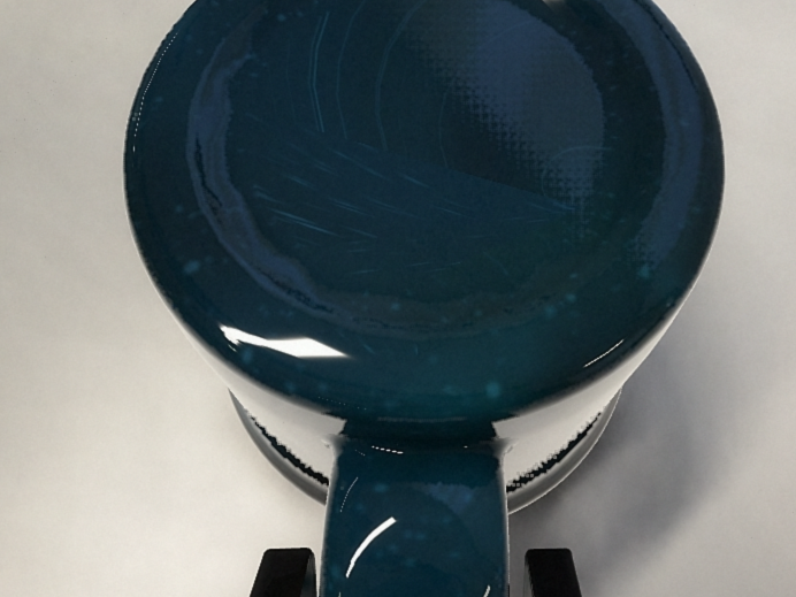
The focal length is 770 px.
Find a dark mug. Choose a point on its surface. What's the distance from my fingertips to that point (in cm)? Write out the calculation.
Where the fingertips would meet: pixel (419, 587), depth ≈ 12.0 cm
Dark mug: pixel (323, 116), depth ≈ 12.2 cm
Forward = object depth - fingertip depth = 12.2 - 12.0 = 0.2 cm
Right of the fingertips ≈ -1.5 cm
Down from the fingertips ≈ -7.4 cm
Total distance = √(forward² + right² + down²) = √(0.2² + (-1.5)² + (-7.4)²) = 7.6 cm
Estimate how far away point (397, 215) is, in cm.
11.4
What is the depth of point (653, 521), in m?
0.177
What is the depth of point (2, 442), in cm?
18.5
